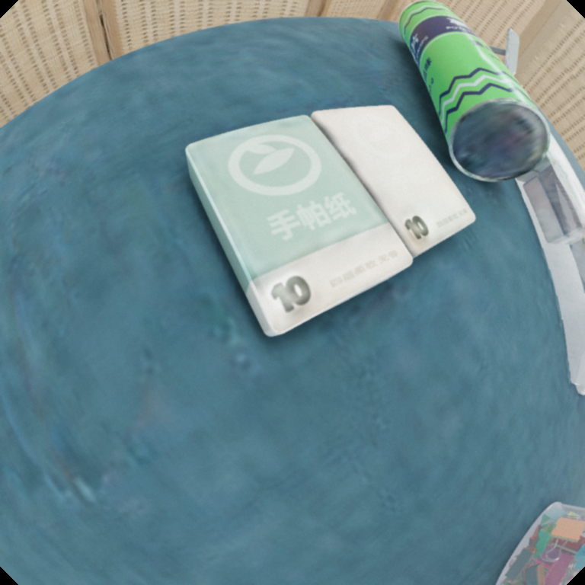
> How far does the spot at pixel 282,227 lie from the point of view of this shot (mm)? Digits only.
81
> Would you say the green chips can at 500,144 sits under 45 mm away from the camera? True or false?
false
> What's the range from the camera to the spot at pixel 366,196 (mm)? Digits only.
91
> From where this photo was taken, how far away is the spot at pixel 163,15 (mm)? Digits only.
332
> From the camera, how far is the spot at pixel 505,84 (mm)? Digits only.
84
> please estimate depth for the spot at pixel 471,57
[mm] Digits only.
97
